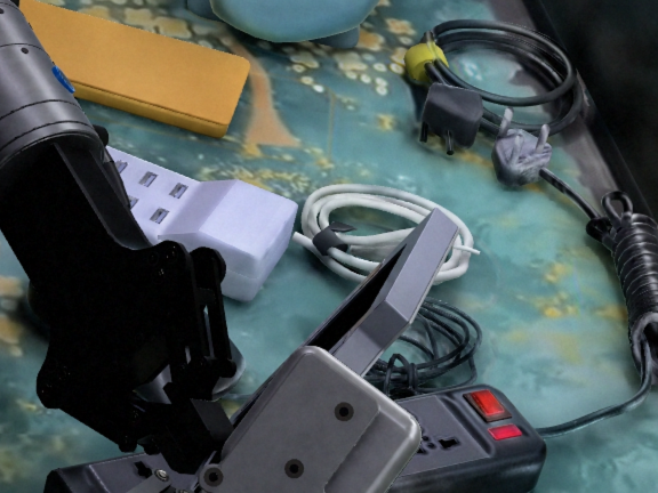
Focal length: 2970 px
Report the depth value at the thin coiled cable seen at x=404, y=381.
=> 5 feet
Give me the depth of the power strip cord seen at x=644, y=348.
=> 5 feet
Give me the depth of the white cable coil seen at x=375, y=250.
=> 5 feet
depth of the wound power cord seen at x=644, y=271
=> 5 feet
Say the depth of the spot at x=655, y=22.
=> 5 feet
